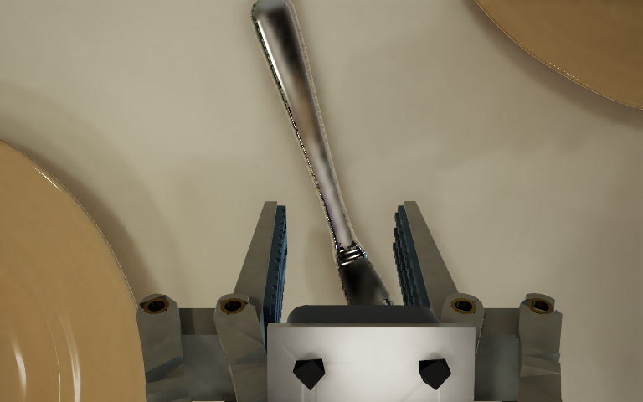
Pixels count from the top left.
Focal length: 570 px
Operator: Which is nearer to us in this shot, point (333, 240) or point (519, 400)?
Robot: Point (519, 400).
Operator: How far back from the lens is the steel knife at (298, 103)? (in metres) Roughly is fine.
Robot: 0.24 m.
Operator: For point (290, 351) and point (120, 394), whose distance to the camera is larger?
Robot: Point (120, 394).
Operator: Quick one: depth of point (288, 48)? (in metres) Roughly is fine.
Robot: 0.24 m.
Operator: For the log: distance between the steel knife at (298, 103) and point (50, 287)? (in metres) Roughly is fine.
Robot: 0.12 m.
